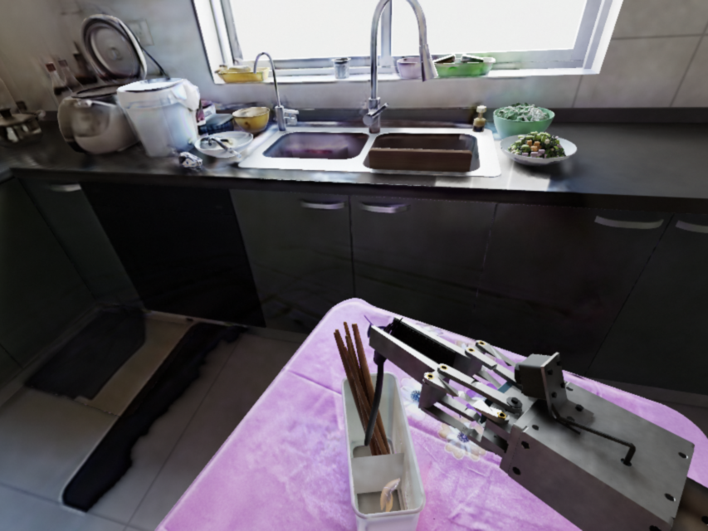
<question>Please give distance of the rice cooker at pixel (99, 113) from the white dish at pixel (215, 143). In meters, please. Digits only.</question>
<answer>0.41</answer>
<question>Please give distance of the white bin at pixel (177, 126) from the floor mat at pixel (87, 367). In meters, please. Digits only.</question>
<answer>1.16</answer>
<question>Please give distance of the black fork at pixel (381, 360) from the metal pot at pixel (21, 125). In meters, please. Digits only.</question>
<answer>1.95</answer>
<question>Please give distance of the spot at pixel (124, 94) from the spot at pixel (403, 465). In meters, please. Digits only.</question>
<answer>1.37</answer>
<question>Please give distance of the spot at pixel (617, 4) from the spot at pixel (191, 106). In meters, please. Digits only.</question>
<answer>1.46</answer>
